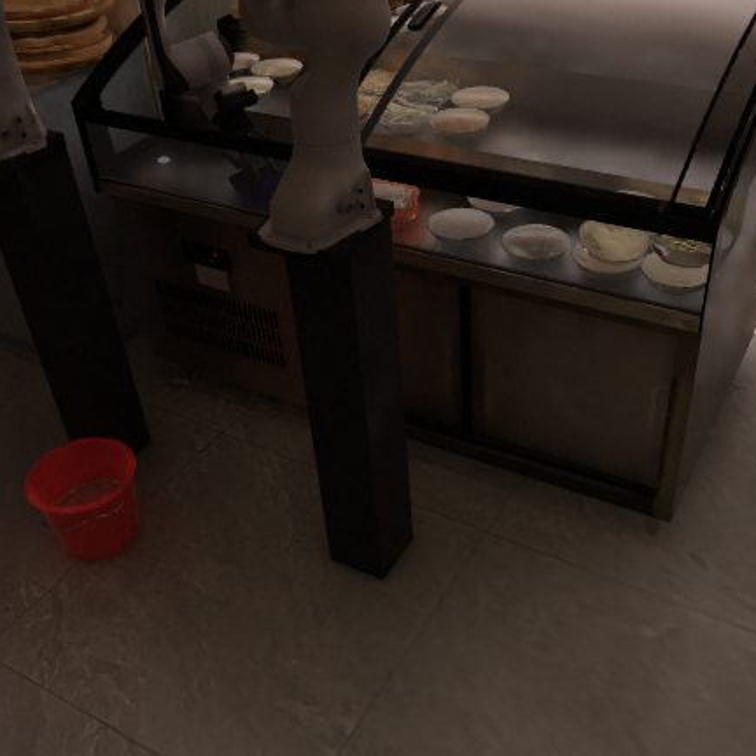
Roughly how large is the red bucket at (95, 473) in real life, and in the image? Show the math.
Physical size ≈ 28.0 cm
Edge pixels: (78, 439), (85, 559)
Apparent size = √((85 - 78)² + (559 - 439)²) = 120 px
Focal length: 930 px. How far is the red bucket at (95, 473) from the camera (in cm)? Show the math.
Depth = focal length · physical size / apparent size = 930 · 28.0 / 120 = 217.0 cm
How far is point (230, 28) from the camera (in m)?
2.549
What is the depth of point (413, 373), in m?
2.238
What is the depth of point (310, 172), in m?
1.521
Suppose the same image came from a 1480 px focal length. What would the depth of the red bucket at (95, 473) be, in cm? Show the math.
Depth = focal length · physical size / apparent size = 1480 · 28.0 / 120 = 345.3 cm
